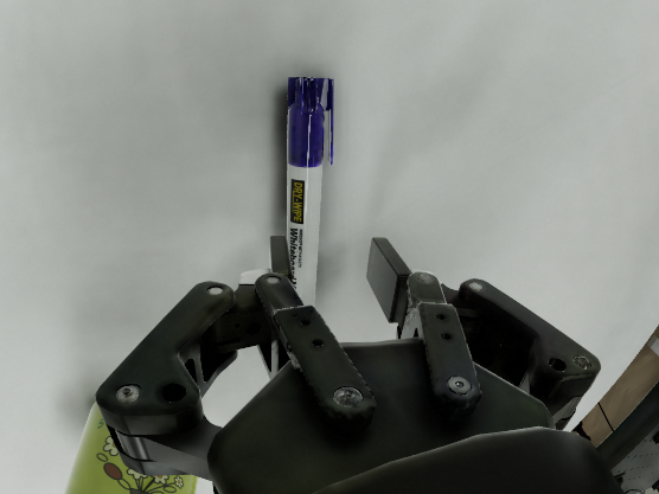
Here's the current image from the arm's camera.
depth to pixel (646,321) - 29.6 cm
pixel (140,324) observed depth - 19.4 cm
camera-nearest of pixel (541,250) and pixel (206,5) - Pixel (206,5)
